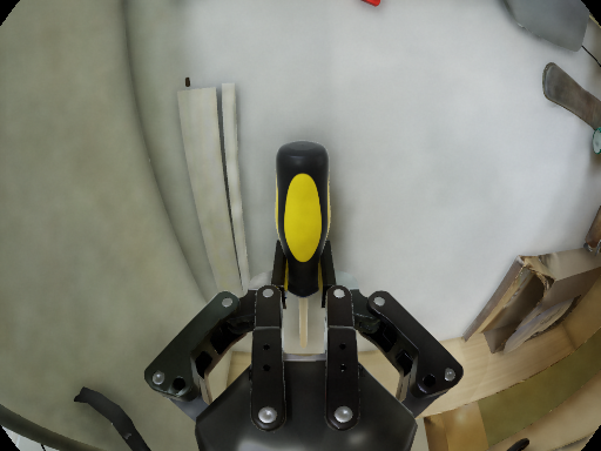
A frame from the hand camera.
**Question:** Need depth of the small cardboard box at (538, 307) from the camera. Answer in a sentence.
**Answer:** In this image, the depth of the small cardboard box at (538, 307) is roughly 164 mm.

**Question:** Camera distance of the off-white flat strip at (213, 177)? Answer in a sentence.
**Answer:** By my estimate, the off-white flat strip at (213, 177) is 131 mm from the camera.

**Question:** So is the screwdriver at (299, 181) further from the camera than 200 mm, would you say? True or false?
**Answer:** false

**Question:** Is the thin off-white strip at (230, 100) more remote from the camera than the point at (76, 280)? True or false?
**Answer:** true

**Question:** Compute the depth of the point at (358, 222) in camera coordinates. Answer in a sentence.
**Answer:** The distance between the lens and the point at (358, 222) is 154 mm.

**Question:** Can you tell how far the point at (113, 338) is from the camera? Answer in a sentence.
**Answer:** Measured from the camera, the point at (113, 338) is 88 mm away.

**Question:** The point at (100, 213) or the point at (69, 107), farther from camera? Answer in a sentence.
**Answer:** For the point at (100, 213) versus the point at (69, 107), the deeper object is the point at (100, 213).

